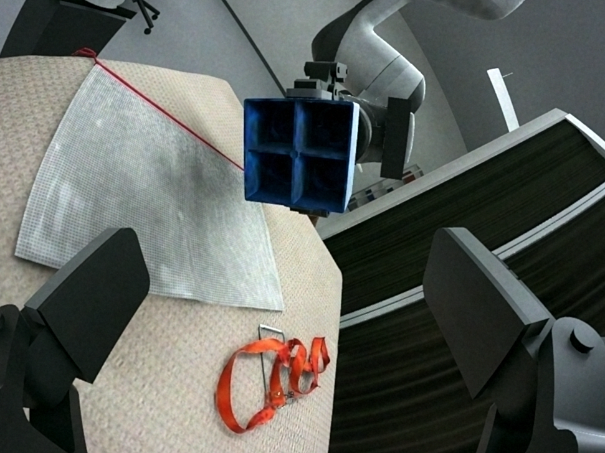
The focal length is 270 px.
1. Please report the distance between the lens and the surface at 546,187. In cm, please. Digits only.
60.1
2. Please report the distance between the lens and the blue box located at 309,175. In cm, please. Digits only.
18.8
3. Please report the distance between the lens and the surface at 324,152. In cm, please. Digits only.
15.5
